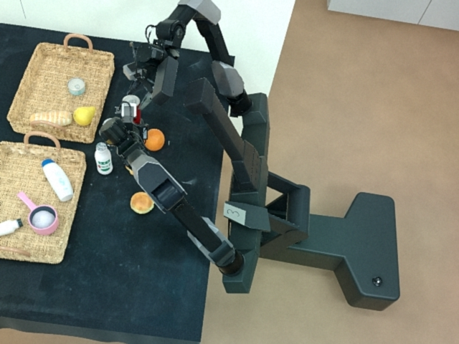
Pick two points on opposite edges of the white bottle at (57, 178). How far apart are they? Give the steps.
Physical size ≈ 5.6 cm
Endpoints: (50, 183), (65, 174)
Size in the image = √((65 − 50)² + (183 − 174)²) = 17 px
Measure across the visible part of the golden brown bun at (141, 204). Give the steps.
Physical size ≈ 7.2 cm
Endpoints: (133, 195), (148, 211)
Size in the image = √((148 − 133)² + (211 − 195)²) = 22 px
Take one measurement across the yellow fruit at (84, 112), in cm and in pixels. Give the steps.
Physical size ≈ 6.4 cm
Endpoints: (84, 106), (84, 125)
Size in the image = 125 − 106 = 19 px
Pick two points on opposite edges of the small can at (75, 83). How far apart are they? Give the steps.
Physical size ≈ 6.9 cm
Endpoints: (75, 77), (77, 95)
Size in the image = √((77 − 75)² + (95 − 77)²) = 18 px
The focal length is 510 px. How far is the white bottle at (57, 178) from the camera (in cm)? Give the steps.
Depth = focal length × physical size / size in the image = 510 × 5.6 / 17 = 168.0 cm
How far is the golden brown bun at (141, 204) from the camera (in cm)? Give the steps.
Depth = focal length × physical size / size in the image = 510 × 7.2 / 22 = 166.9 cm
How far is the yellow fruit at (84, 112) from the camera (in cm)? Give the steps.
Depth = focal length × physical size / size in the image = 510 × 6.4 / 19 = 171.8 cm
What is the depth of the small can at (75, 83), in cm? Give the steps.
Depth = focal length × physical size / size in the image = 510 × 6.9 / 18 = 195.5 cm
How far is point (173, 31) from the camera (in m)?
1.50
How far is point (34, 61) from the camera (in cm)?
187.8
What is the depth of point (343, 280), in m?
2.18
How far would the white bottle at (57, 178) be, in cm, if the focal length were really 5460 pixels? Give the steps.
Depth = focal length × physical size / size in the image = 5460 × 5.6 / 17 = 1798.6 cm
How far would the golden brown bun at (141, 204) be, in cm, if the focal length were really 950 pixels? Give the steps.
Depth = focal length × physical size / size in the image = 950 × 7.2 / 22 = 310.9 cm
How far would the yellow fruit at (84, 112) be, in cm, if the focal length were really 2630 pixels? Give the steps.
Depth = focal length × physical size / size in the image = 2630 × 6.4 / 19 = 885.9 cm
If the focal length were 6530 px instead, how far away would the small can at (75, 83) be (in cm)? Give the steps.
Depth = focal length × physical size / size in the image = 6530 × 6.9 / 18 = 2503.2 cm
